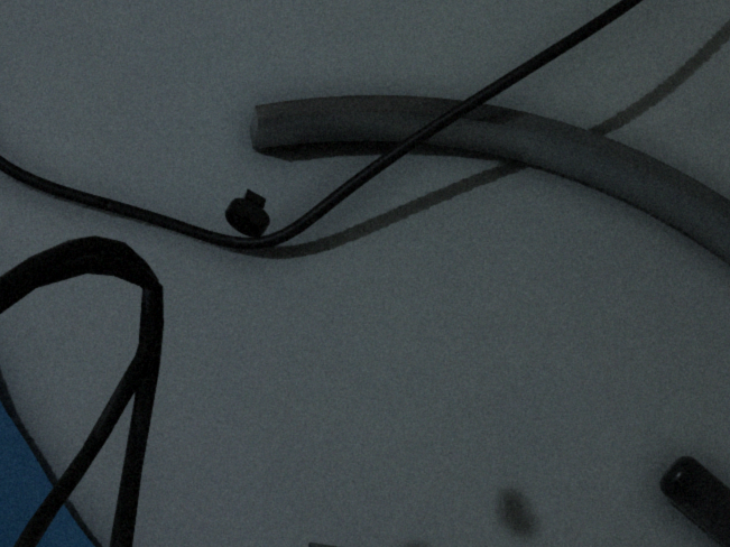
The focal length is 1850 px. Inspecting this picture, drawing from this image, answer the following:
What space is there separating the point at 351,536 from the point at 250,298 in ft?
0.256

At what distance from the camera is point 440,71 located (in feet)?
1.945

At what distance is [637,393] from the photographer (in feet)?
1.862

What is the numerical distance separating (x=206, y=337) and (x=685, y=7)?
197mm

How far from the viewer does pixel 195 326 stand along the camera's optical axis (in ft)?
1.812

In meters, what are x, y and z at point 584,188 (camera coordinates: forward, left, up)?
(0.587, -0.069, 0.027)

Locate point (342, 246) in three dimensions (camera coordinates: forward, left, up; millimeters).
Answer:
(568, 7, 8)

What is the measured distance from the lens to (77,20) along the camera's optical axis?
1.899 feet

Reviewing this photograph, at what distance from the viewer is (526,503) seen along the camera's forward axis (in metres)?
0.551

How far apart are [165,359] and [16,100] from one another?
0.094 m

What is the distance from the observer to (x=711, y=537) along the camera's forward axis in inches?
21.90

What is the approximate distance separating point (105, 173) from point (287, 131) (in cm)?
5.7

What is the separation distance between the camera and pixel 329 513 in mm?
540

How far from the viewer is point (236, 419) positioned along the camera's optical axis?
1.788 ft

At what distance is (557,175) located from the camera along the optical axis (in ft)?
1.927

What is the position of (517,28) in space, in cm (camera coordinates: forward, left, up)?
(60.2, -4.9, 7.9)
